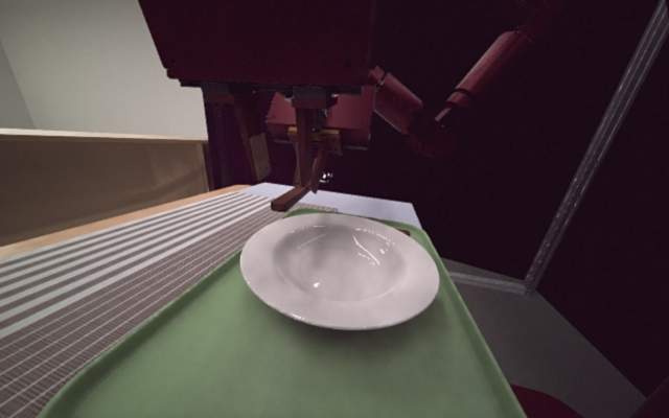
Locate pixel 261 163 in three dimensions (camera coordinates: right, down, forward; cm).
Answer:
(-6.8, -4.3, 18.3)

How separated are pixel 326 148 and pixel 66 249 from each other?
0.36 metres

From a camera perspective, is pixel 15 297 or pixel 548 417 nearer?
pixel 15 297

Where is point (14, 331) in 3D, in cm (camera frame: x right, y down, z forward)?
(-24.5, 9.4, 14.9)

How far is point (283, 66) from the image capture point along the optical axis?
121mm

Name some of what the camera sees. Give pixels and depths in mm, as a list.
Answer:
- white deep plate (304, 284): 206 mm

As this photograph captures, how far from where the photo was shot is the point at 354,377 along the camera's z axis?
13.6 cm

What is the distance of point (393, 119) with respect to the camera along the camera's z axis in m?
0.39

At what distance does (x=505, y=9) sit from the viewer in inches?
15.71

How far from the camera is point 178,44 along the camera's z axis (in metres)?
0.13

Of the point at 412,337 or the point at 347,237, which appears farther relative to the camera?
the point at 347,237

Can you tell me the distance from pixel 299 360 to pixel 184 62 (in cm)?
22.5

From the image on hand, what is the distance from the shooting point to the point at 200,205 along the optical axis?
0.43 metres

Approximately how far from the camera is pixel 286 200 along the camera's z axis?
18.8 centimetres

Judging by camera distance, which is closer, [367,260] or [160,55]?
[160,55]

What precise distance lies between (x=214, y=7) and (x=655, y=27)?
66.18 inches

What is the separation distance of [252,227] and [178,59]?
0.844 feet

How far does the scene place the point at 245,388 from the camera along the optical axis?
4.93 inches
